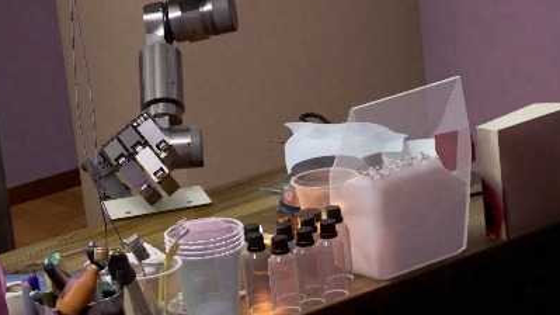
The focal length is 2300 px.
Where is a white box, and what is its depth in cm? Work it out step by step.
Position in the image: (518, 151)
Edge pixels: (528, 105), (539, 227)
Span in pixels = sqrt((539 - 528)^2 + (227 - 105)^2) = 122 px
Actual span: about 16.8 cm
Distance = focal length * actual span / span in pixels = 2300 * 16.8 / 122 = 316.7 cm
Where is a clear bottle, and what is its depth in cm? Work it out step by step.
Position in the image: (309, 269)
Edge pixels: (303, 226), (314, 307)
Span in pixels = sqrt((314 - 303)^2 + (307 - 226)^2) = 82 px
Actual span: about 10.6 cm
Distance = focal length * actual span / span in pixels = 2300 * 10.6 / 82 = 297.3 cm
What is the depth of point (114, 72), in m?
5.12
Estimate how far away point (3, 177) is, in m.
3.61
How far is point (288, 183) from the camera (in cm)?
325.3
